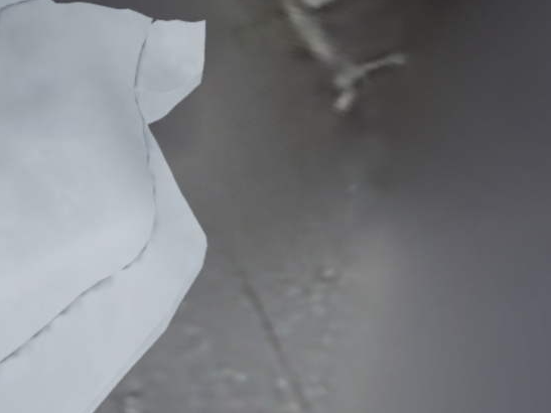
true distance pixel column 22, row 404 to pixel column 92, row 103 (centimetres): 16.6
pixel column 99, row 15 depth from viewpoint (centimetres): 67.7
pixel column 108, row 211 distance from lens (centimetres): 64.1
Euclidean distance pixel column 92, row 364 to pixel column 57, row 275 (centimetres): 5.3
